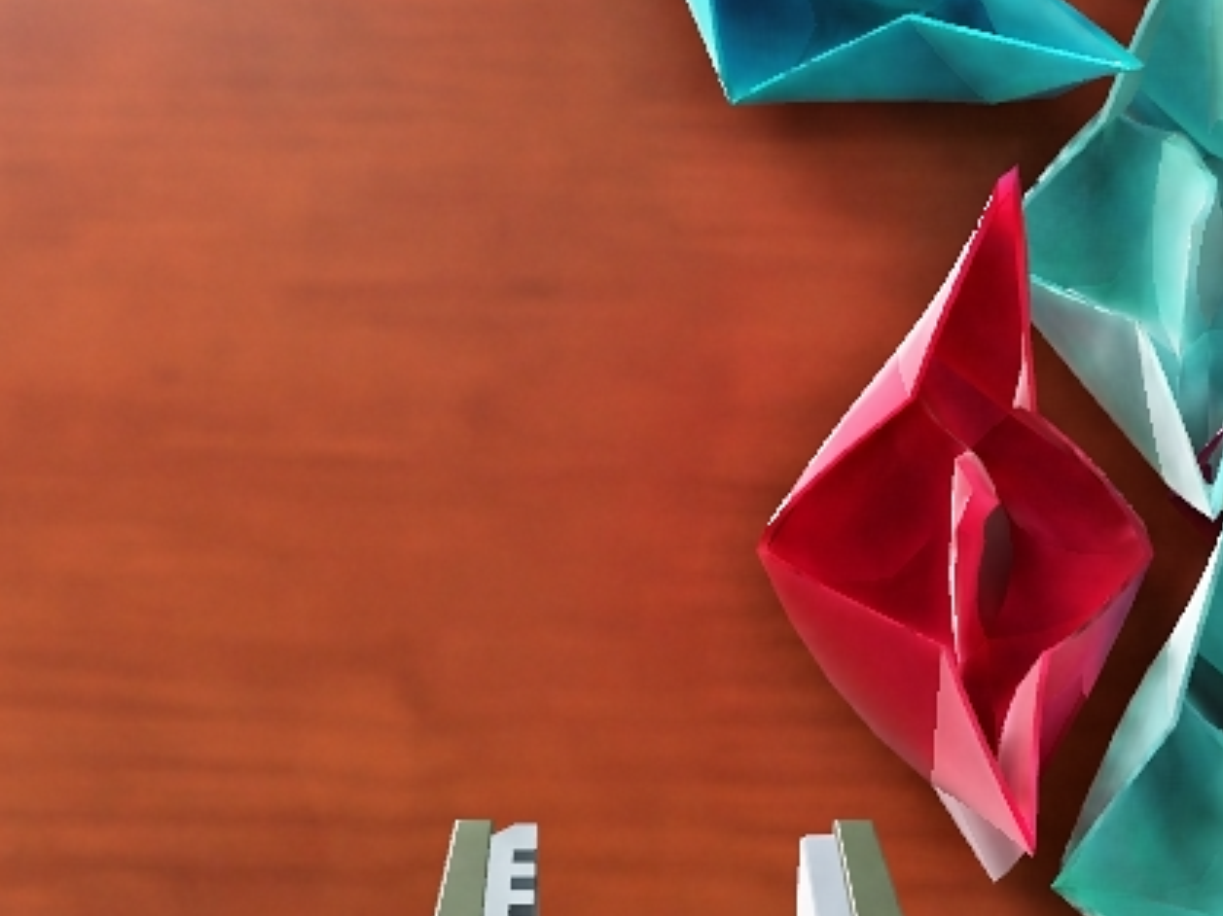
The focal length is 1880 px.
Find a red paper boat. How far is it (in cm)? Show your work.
Position in the image: (947, 503)
Opposite edges: (846, 417), (1129, 606)
Size in the image = √((1129 − 846)² + (606 − 417)²) = 340 px
Real size ≈ 3.9 cm
Distance = focal length × real size ÷ size in the image = 1880 × 3.9 ÷ 340 = 21.6 cm
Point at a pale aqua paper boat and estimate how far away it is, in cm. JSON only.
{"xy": [1154, 182], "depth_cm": 22.4}
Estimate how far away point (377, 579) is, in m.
0.231
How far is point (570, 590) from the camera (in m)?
0.231
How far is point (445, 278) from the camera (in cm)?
23.8
